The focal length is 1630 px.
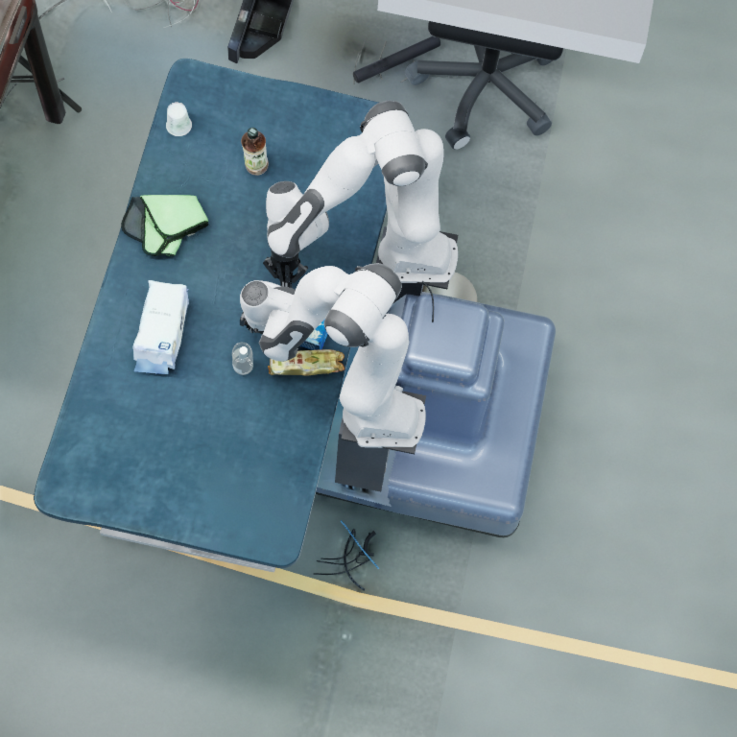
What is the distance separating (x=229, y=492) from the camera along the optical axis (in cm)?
434.1

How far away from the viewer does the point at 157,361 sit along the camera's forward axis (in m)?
4.404

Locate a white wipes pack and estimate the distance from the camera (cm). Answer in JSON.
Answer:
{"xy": [156, 354], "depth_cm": 438.3}

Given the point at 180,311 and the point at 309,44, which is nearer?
the point at 180,311

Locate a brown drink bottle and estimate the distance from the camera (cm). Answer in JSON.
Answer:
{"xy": [255, 164], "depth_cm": 463.1}

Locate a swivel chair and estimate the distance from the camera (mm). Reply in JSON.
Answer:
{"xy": [486, 57], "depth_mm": 5497}

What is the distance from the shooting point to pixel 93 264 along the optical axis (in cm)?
538.6

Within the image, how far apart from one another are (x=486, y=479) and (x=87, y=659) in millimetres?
1314

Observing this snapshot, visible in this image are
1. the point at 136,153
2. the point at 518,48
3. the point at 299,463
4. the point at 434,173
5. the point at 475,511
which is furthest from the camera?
the point at 136,153

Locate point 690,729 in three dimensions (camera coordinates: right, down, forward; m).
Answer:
(0.968, 1.086, 4.906)

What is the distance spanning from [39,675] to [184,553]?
56.3cm

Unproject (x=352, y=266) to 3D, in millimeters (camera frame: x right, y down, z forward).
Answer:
(-45, -288, 4601)

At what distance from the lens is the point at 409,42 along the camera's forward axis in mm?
5754

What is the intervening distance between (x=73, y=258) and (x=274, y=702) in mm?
1613

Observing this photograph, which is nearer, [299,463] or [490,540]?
[299,463]

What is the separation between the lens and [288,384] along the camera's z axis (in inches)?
175.66

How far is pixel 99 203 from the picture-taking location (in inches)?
215.29

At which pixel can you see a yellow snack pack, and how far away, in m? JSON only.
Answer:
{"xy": [306, 358], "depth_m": 4.438}

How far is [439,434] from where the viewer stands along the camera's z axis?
4.847 meters

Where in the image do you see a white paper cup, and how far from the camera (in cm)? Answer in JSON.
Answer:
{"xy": [183, 124], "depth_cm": 469.0}

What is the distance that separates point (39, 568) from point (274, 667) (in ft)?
2.574

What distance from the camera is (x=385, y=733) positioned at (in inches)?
191.44
